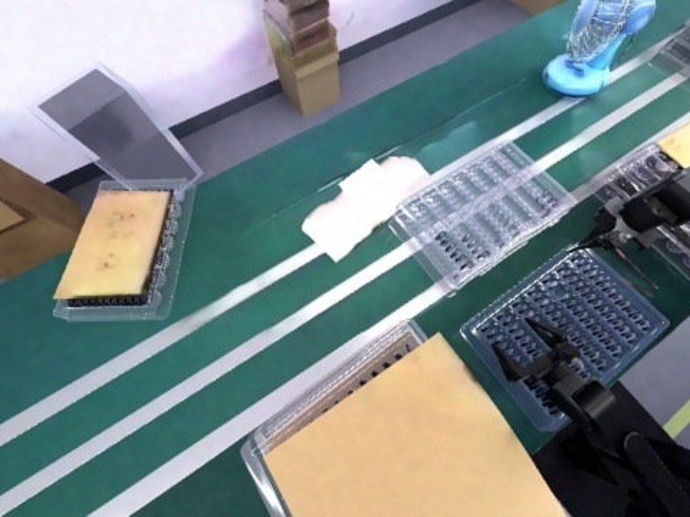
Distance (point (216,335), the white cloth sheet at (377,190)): 62.0 cm
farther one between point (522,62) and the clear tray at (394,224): point (522,62)
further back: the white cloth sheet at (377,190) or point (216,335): the white cloth sheet at (377,190)
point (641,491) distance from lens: 45.2 cm
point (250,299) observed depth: 76.8 cm
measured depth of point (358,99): 203.6 cm
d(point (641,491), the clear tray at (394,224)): 69.6 cm
